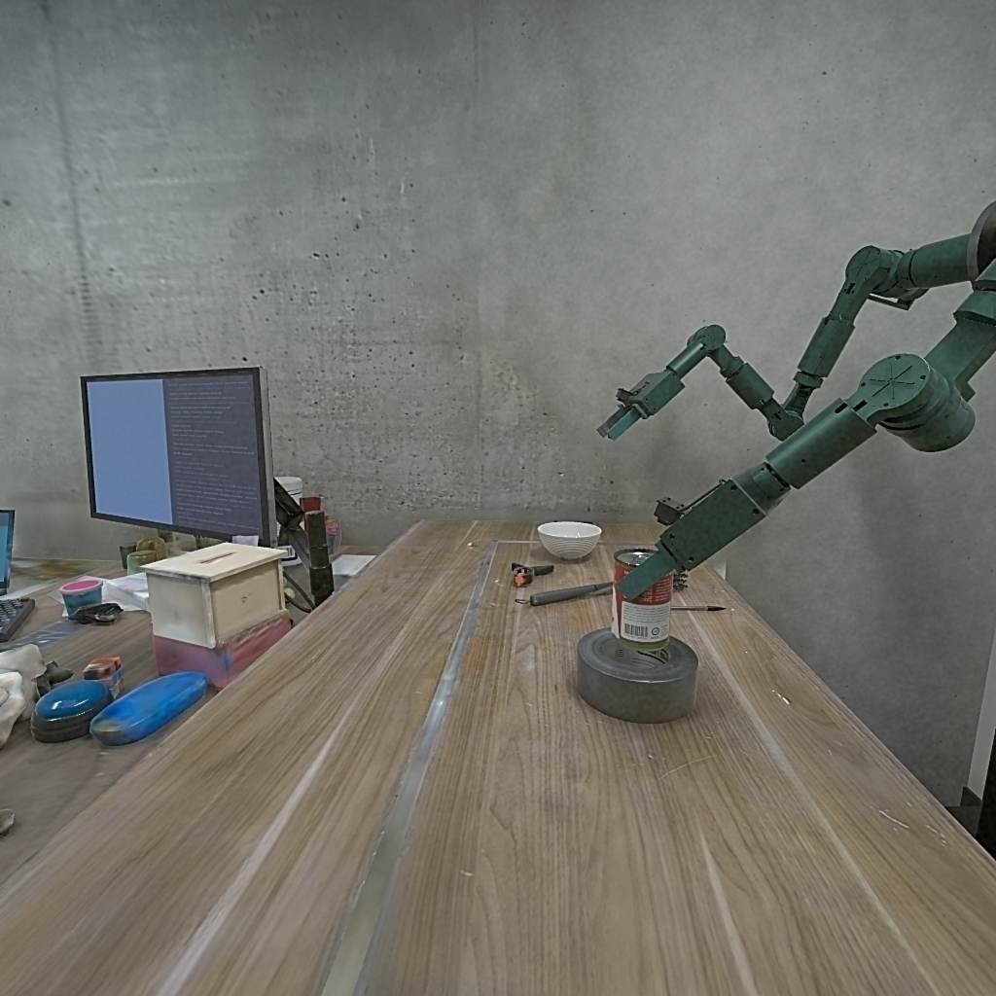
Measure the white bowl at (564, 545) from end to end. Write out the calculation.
Actual size ≈ 12.1 cm
Edge pixels: (542, 541), (598, 541)
Size in the image = 598 - 542 = 56 px
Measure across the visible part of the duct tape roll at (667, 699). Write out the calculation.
Actual size ≈ 13.4 cm
Edge pixels: (576, 669), (697, 685)
Size in the image = √((697 - 576)² + (685 - 669)²) = 122 px
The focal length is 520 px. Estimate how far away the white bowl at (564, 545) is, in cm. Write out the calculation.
Depth = focal length · actual size / size in the image = 520 · 12.1 / 56 = 112.4 cm
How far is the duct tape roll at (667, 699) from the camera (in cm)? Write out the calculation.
Depth = focal length · actual size / size in the image = 520 · 13.4 / 122 = 57.1 cm
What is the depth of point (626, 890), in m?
0.369
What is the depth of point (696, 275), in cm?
136.2
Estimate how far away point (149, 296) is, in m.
1.535
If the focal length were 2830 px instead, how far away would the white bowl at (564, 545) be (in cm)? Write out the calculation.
Depth = focal length · actual size / size in the image = 2830 · 12.1 / 56 = 611.5 cm
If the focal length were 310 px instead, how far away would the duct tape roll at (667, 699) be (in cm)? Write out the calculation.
Depth = focal length · actual size / size in the image = 310 · 13.4 / 122 = 34.0 cm
